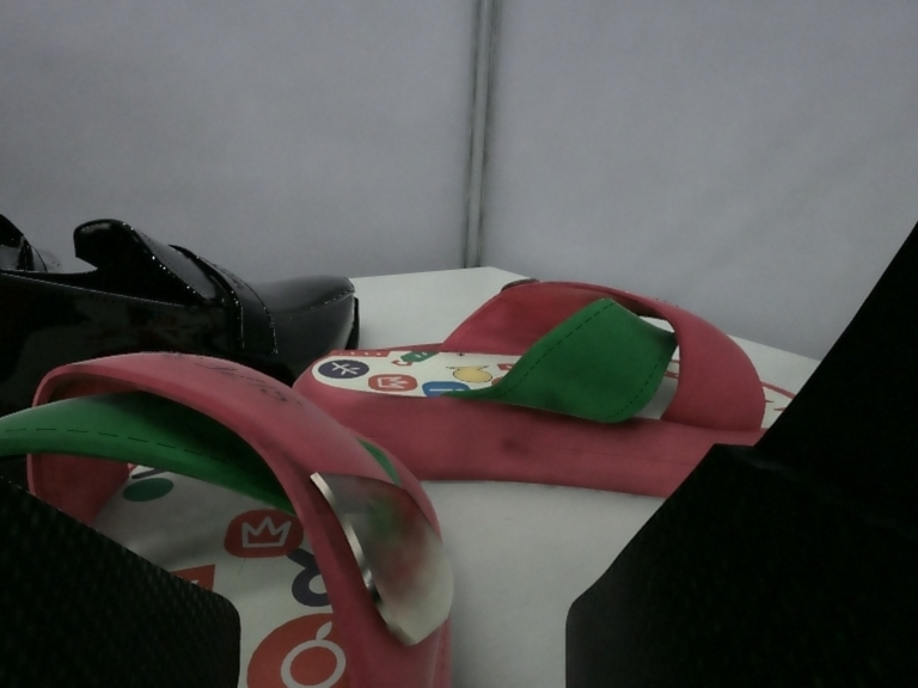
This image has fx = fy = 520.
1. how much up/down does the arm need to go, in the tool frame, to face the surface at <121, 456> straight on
up: 0.5 inches
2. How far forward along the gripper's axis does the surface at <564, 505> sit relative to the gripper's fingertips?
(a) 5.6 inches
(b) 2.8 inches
(a)
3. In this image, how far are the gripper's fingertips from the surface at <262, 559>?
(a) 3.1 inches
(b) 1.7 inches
(a)
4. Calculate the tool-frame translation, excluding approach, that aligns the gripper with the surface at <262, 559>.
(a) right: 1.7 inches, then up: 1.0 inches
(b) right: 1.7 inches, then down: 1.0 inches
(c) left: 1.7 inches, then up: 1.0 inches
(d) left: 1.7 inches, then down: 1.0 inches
(d)
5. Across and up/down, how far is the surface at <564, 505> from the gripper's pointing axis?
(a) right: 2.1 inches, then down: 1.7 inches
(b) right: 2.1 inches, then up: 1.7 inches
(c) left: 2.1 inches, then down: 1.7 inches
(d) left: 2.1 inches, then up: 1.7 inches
(a)
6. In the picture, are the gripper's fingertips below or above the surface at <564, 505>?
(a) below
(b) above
(a)
